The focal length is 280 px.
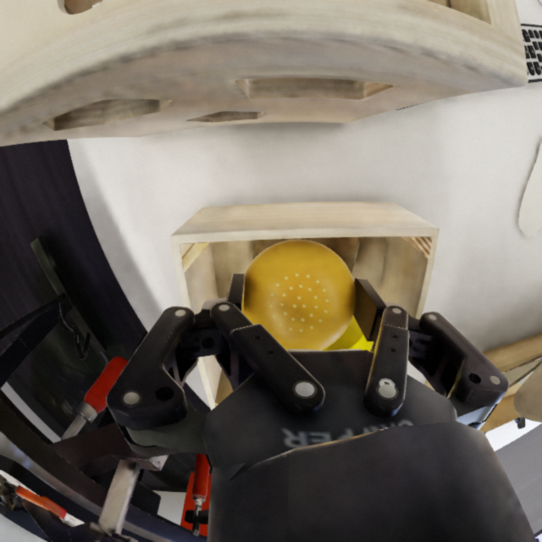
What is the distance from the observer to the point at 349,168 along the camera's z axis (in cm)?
16.9

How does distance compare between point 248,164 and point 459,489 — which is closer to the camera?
point 459,489

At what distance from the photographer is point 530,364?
110 millimetres

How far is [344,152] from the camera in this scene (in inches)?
6.47

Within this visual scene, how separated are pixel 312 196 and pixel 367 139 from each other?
5.3 centimetres

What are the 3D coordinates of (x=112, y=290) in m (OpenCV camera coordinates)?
(-0.686, 0.082, 1.074)

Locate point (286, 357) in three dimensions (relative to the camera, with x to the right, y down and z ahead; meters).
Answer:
(0.005, 0.027, 0.084)

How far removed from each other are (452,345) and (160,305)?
0.203m

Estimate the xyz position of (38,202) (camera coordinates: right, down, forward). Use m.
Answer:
(-1.017, -0.298, 0.902)

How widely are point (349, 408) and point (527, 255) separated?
0.851 feet

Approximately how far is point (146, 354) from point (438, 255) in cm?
20.8

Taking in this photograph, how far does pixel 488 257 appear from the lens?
193 mm

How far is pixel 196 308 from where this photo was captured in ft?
0.493

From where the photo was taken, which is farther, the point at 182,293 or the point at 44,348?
the point at 44,348

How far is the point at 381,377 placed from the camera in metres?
0.077

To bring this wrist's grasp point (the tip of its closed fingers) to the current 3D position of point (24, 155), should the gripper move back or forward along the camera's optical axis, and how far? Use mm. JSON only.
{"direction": "forward", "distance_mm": 636}

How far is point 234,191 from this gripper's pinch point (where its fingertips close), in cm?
7.3

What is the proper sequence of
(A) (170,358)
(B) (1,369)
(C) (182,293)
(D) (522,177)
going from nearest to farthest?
(A) (170,358) < (C) (182,293) < (D) (522,177) < (B) (1,369)

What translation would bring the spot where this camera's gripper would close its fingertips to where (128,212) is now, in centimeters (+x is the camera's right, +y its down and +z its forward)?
(-12.1, -5.0, 1.0)

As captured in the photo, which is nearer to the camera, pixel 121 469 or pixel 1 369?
pixel 121 469

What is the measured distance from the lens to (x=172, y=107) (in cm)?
7.7

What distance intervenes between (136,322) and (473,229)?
4.114 ft

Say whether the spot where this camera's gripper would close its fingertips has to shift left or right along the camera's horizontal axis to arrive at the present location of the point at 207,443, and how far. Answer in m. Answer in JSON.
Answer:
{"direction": "left", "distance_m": 0.034}

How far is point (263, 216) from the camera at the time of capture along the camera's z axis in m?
0.146

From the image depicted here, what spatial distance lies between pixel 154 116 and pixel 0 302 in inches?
76.62

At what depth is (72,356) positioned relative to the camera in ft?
4.168

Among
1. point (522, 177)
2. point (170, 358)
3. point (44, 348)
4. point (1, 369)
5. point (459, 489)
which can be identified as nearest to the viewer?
point (459, 489)
